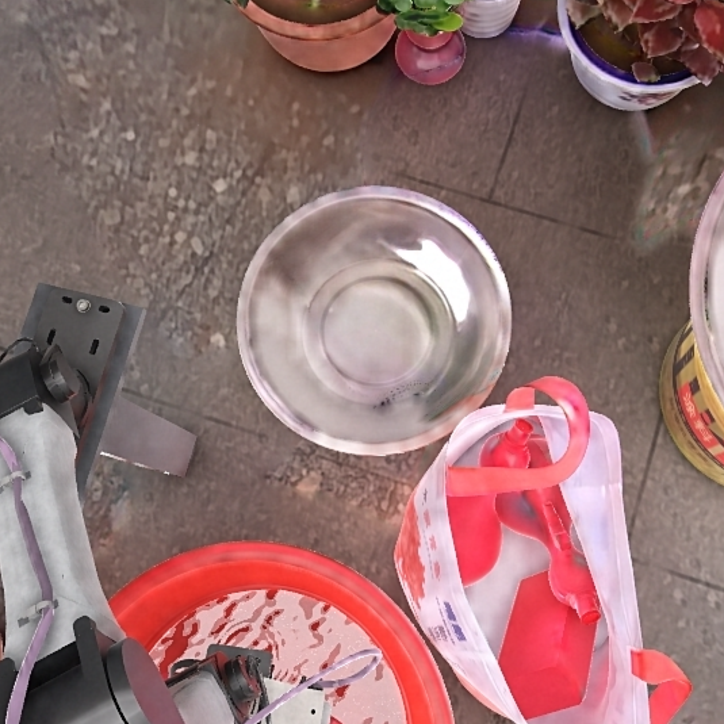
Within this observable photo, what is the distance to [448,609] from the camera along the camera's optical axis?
0.989 metres

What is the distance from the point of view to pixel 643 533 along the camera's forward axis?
1247mm

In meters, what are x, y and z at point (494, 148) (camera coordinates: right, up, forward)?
(0.186, 0.300, 1.364)

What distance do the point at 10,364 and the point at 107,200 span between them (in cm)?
69.5

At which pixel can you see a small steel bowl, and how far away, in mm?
(362,298), 1330 mm

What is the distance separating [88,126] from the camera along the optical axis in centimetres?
141.6

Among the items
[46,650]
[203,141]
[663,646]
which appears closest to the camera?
[46,650]

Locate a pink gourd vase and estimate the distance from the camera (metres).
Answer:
(429, 22), 1.163 metres

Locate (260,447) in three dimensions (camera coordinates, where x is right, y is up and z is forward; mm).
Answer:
(-133, -111, 1306)

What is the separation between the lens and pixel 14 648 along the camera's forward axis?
1.990 ft

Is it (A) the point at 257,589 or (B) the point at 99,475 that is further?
(B) the point at 99,475

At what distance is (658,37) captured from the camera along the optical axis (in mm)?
1106

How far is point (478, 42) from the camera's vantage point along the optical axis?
1397 mm

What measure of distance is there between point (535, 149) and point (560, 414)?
0.492 m

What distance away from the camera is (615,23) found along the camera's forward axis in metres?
1.126

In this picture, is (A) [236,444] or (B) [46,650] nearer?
(B) [46,650]

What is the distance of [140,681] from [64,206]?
0.949 m

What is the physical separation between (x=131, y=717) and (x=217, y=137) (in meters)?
0.983

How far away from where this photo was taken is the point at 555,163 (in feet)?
4.438
